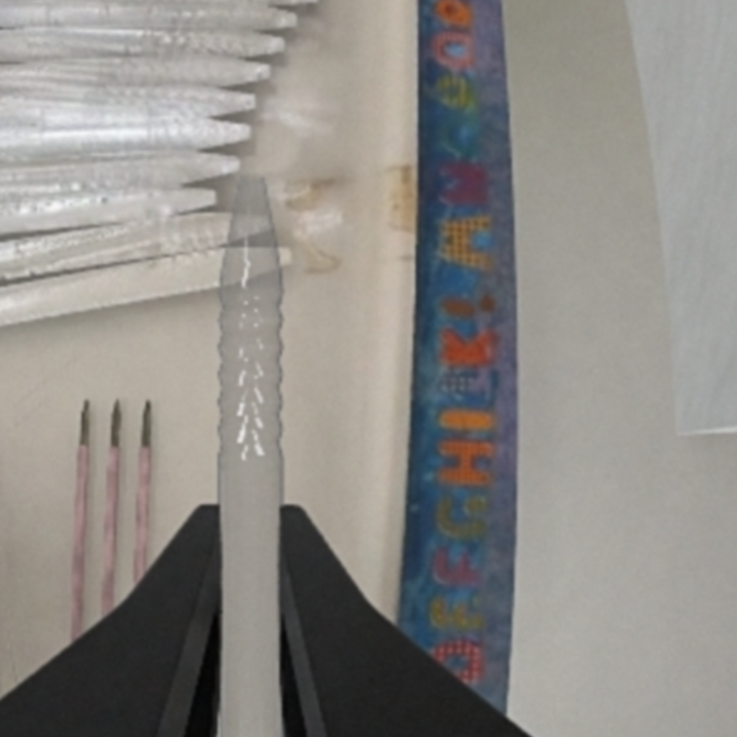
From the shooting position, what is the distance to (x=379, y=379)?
19.7 centimetres

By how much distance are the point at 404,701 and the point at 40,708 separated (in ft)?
0.093

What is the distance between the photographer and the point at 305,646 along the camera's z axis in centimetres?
7.0

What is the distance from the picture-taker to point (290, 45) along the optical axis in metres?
0.220

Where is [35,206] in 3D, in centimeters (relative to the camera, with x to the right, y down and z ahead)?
(-8.5, -4.2, 19.5)

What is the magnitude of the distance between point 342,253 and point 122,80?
0.076 meters

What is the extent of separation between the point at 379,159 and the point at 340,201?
16 mm

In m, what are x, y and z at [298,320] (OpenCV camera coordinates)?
(-0.018, -0.012, 0.210)

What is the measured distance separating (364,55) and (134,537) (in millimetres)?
144

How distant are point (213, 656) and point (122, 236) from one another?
128mm

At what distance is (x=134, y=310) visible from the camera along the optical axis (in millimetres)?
204

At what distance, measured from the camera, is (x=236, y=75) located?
20.9 cm

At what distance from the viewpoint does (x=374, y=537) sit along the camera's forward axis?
0.192 meters

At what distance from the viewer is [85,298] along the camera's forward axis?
0.194m

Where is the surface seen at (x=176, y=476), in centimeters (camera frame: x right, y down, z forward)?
(-4.8, 2.7, 20.0)

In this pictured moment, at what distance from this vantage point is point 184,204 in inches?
7.96

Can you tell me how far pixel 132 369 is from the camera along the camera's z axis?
0.202 meters

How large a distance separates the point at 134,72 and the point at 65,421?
0.095m
